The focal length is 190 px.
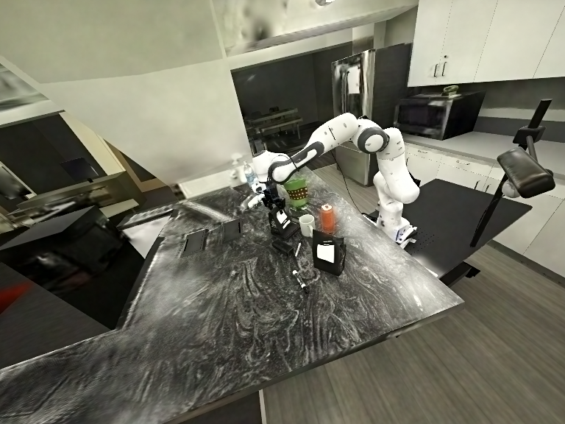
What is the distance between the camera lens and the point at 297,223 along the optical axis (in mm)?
1124

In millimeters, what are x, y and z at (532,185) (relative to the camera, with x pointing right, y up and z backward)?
(507, 53, -376)

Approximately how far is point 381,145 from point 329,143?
0.654 ft

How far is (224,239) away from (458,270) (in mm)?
1804

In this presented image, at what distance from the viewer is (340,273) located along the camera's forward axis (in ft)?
2.591

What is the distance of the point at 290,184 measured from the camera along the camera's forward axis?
3.977 ft

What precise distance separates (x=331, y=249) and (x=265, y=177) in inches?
17.68

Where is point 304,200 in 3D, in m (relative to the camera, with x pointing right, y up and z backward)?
(0.156, 0.079, -1.287)

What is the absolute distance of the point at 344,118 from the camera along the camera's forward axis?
2.419 feet

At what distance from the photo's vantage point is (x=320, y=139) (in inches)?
29.76

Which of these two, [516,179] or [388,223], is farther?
[388,223]

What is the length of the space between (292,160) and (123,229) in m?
1.752

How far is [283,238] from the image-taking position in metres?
1.026

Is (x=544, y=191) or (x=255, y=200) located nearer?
(x=544, y=191)

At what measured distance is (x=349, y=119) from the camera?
0.731 meters

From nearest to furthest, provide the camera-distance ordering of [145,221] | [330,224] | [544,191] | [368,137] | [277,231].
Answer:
1. [544,191]
2. [368,137]
3. [330,224]
4. [277,231]
5. [145,221]

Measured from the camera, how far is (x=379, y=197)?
3.313 feet
